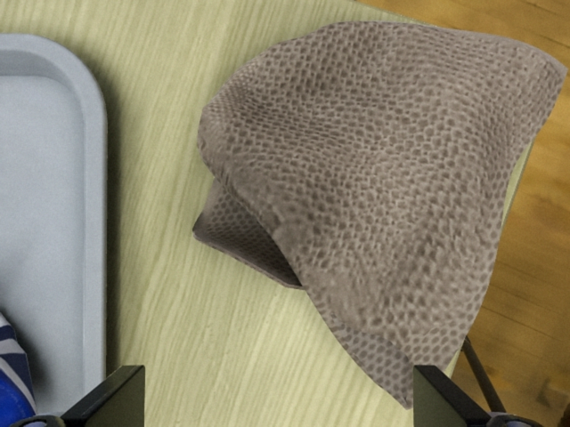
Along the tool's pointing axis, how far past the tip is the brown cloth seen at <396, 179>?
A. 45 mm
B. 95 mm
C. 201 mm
A
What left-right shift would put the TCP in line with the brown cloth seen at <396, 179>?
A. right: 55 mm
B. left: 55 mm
A
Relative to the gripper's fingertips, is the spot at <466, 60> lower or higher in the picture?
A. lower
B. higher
B
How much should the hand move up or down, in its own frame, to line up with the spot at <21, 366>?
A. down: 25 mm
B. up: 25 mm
A
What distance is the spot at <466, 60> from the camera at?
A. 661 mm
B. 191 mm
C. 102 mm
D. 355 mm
B
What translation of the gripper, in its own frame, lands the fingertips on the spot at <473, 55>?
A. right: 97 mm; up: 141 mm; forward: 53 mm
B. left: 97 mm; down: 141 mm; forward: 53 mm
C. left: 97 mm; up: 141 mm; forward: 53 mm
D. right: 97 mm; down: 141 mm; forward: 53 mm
A
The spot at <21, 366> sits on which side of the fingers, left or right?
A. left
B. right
A
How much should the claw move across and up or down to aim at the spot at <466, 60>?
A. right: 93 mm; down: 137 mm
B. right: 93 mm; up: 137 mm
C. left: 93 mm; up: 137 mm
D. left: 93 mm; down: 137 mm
B
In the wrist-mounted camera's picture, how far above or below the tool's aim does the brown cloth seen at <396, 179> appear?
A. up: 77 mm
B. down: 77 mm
A
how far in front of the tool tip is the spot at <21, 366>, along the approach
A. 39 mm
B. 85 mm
B
